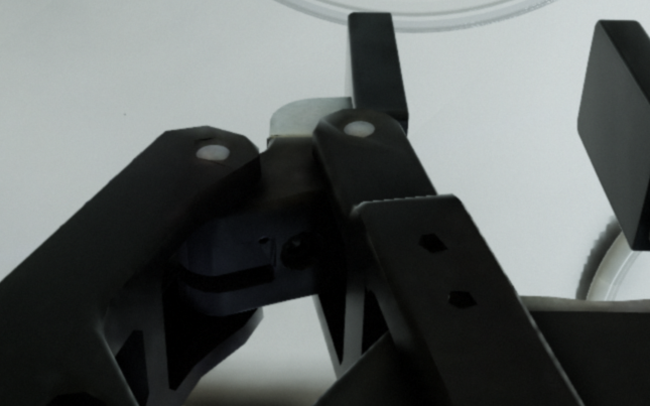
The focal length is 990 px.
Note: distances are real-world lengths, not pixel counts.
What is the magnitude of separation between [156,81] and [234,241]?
0.17m

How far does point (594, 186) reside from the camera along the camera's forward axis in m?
0.29

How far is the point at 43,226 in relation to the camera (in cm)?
31.2

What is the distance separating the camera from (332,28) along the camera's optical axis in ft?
0.89

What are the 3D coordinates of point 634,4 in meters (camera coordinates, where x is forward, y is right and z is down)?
(0.262, 0.082, -0.053)

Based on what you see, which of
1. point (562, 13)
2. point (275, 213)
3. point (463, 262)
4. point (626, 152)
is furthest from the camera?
point (562, 13)

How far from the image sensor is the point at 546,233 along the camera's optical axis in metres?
0.30

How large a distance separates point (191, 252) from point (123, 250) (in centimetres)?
2.0

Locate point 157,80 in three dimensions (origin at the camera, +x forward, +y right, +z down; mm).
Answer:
(283, -48, -35)

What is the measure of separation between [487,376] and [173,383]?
0.05 metres

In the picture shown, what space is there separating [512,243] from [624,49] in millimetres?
155

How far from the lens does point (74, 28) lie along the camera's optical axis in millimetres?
277

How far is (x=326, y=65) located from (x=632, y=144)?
143 mm

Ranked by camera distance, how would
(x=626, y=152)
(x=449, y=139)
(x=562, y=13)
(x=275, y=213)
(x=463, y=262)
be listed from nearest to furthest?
(x=463, y=262) < (x=275, y=213) < (x=626, y=152) < (x=562, y=13) < (x=449, y=139)

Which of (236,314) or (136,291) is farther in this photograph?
(236,314)

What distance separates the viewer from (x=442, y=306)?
89 mm

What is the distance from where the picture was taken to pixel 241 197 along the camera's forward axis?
4.57 inches

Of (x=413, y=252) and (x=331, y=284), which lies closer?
(x=413, y=252)

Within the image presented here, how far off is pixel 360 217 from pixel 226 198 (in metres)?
0.02

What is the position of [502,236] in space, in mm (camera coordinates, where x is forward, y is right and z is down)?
(301, 54, 10)

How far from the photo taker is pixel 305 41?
0.27 meters

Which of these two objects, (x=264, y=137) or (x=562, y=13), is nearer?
(x=562, y=13)

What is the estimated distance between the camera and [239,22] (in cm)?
27.3
